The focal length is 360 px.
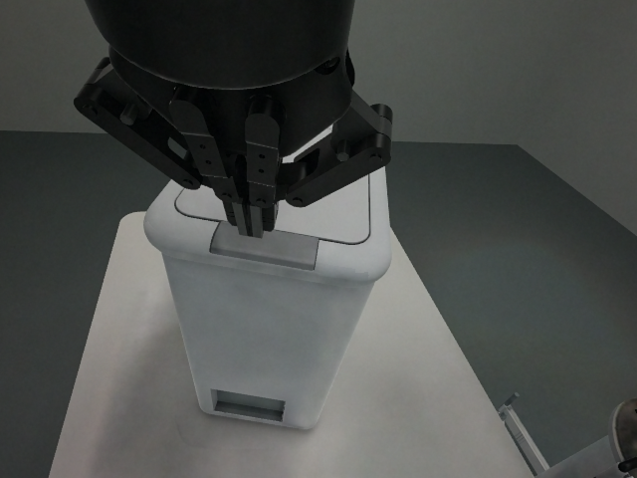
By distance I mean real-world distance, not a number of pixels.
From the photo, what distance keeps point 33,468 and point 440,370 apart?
46.47 inches

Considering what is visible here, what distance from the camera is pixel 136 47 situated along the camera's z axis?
85mm

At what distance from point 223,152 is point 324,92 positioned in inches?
2.05

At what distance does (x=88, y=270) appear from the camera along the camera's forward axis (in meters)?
1.560

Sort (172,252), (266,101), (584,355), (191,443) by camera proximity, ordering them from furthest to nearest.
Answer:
(584,355), (191,443), (172,252), (266,101)

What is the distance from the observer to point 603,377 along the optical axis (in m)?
1.515

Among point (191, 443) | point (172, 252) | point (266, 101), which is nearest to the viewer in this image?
point (266, 101)

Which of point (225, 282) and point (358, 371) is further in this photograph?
point (358, 371)

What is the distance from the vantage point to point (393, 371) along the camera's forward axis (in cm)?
56.4

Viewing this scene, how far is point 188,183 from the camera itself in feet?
0.555

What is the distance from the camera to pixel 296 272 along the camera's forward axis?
25.4cm

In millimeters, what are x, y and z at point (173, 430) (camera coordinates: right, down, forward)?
(-186, 246, 457)

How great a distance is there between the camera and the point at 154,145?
152 mm

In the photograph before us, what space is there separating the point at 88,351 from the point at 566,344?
1865 millimetres

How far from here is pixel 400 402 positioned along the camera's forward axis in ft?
1.730

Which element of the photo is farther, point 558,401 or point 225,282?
point 558,401

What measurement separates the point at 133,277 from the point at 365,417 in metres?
0.453

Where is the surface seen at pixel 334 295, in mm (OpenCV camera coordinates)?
(13, 45, 282)

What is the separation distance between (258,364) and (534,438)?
136.6cm

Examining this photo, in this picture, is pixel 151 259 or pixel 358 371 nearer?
pixel 358 371

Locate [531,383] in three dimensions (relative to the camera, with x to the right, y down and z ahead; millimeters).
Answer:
(865, 586, 1445)

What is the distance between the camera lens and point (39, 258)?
1572 mm

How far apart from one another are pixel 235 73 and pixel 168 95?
5.3cm
